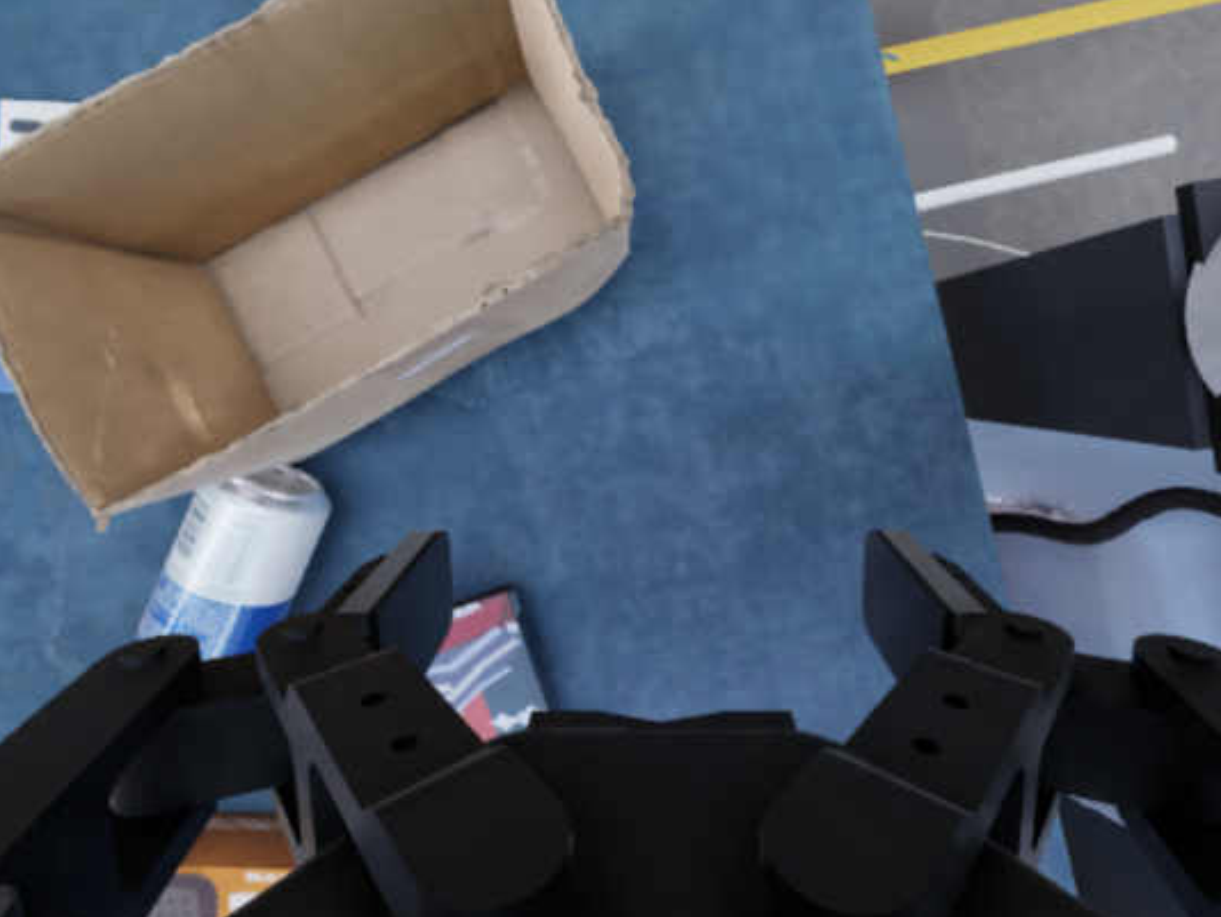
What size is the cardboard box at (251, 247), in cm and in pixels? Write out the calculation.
Real span ≈ 24.3 cm
Opposite edges: (11, 381), (580, 64)
Span in pixels = √((580 − 11)² + (381 − 64)²) = 651 px
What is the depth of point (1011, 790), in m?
0.07
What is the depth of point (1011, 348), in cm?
58.1
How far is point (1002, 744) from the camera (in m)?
0.07
